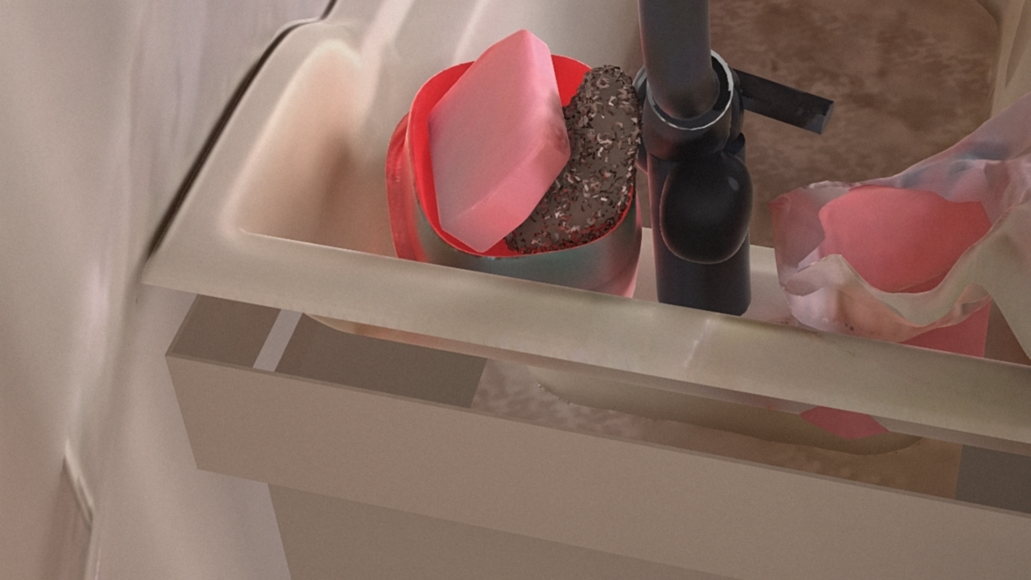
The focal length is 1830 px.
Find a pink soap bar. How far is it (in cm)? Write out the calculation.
Position in the image: (476, 130)
Endpoints: (438, 209), (555, 79)
Size in the image = √((555 - 438)² + (209 - 79)²) = 175 px
True size ≈ 6.8 cm
Depth = focal length × true size / size in the image = 1830 × 6.8 / 175 = 71.1 cm
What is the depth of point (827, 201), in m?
0.68
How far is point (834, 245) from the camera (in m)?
0.66
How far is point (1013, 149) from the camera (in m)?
0.68
